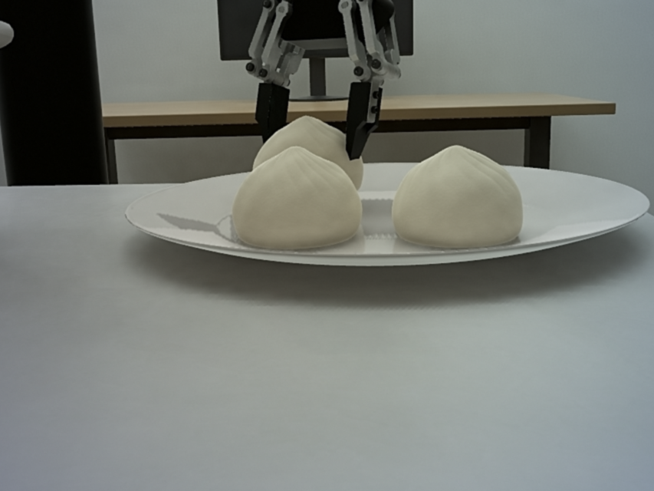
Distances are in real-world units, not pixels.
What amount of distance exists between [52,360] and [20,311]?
73 millimetres

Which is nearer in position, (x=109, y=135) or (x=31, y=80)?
(x=31, y=80)

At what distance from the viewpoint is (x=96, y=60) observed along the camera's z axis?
3.419ft

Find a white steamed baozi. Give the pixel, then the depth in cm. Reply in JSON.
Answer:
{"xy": [461, 201], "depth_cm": 41.3}

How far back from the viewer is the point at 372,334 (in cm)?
31.2

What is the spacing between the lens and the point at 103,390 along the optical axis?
0.869ft

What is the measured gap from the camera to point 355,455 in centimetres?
21.6

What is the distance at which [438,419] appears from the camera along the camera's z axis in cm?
23.7

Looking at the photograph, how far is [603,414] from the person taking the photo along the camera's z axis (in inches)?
9.31

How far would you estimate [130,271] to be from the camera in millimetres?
420

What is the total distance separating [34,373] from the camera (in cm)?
28.2

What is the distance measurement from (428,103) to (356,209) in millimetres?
1737

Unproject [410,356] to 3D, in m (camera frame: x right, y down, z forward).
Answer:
(0.030, 0.040, 0.288)

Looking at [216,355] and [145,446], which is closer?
[145,446]

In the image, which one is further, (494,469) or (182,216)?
(182,216)

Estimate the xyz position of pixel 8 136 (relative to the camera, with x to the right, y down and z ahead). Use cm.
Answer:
(-40.7, -13.9, 101.0)

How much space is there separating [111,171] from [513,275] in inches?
83.35

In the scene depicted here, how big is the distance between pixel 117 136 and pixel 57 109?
1383 mm
